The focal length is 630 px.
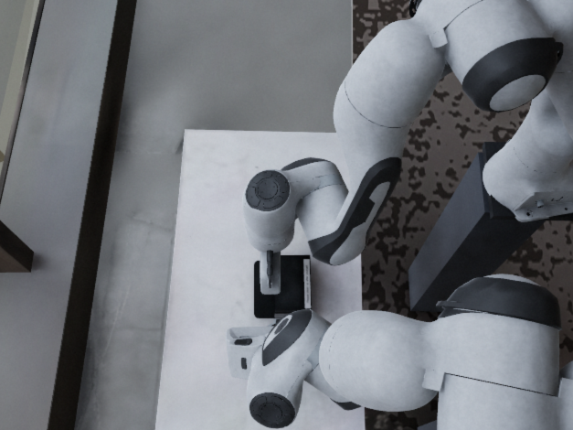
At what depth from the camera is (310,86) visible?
2.391 metres

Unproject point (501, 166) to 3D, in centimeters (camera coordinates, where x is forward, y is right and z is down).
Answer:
(123.6, 42.2, -9.4)

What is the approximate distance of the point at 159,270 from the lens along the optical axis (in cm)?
210.7

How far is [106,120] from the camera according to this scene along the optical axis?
89.86 inches

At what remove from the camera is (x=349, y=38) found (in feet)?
8.129

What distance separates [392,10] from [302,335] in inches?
75.77

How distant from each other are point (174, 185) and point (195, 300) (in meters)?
1.003

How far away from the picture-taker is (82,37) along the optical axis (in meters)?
2.387

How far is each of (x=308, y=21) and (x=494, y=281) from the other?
6.793 feet

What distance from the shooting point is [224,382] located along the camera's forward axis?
48.24 inches

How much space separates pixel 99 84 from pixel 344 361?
190.7 cm

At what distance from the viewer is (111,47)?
2380 mm

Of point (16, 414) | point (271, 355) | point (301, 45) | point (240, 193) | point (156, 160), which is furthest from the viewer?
point (301, 45)

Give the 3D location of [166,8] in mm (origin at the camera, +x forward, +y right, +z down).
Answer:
(2532, -481, -829)

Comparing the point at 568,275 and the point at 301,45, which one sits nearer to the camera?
the point at 568,275

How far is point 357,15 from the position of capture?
2518 millimetres

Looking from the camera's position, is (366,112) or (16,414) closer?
(366,112)

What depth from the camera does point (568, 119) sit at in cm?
94.7

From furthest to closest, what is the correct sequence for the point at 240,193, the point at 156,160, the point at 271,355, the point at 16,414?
1. the point at 156,160
2. the point at 16,414
3. the point at 240,193
4. the point at 271,355

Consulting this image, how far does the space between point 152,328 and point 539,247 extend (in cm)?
132.5

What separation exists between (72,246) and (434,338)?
166.3cm

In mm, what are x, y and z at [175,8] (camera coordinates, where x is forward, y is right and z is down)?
(2532, -448, -829)

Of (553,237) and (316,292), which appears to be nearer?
(316,292)
